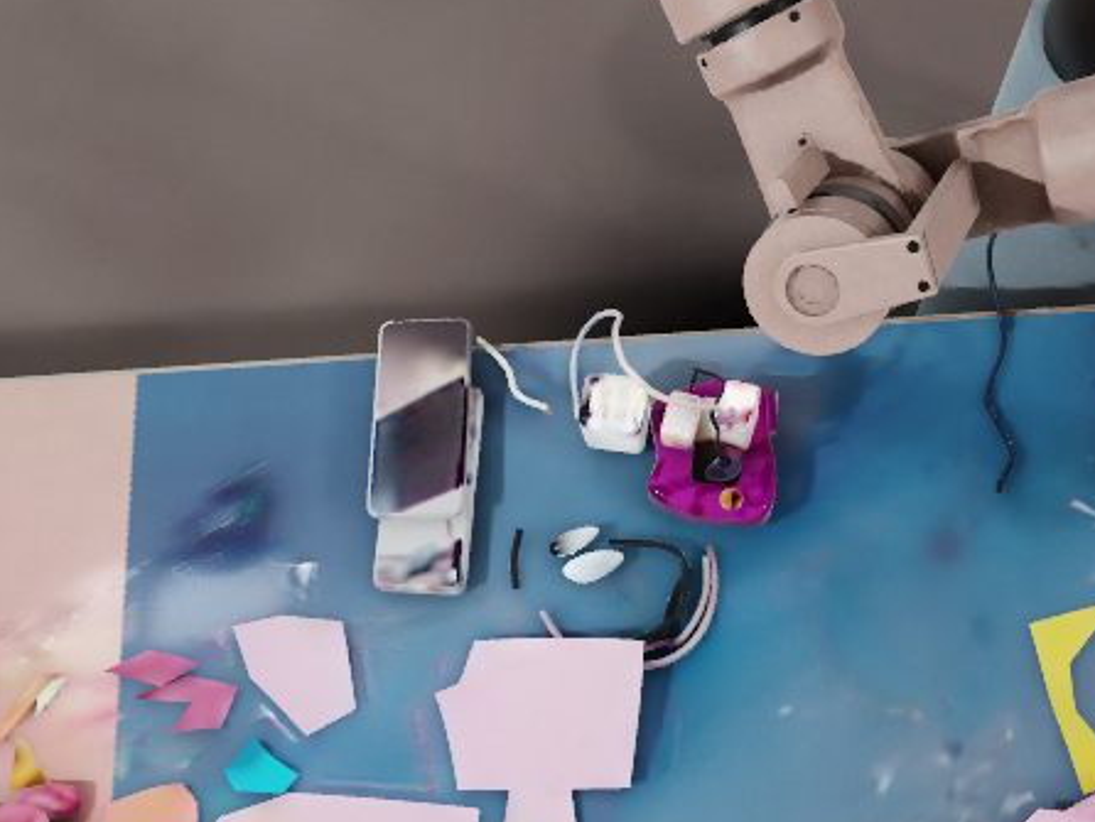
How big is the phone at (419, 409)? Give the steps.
Physical span ≈ 15.9 cm
Edge pixels: (415, 517), (424, 319)
Apparent span = √((424 - 415)² + (517 - 319)²) = 198 px
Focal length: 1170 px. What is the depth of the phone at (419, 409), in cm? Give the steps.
Distance from the camera = focal length × physical span / apparent span = 1170 × 15.9 / 198 = 94.0 cm
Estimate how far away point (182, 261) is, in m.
1.884
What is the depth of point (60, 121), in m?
2.017
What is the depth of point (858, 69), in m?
1.781
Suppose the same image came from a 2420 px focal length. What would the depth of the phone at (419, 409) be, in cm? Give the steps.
Distance from the camera = focal length × physical span / apparent span = 2420 × 15.9 / 198 = 194.3 cm
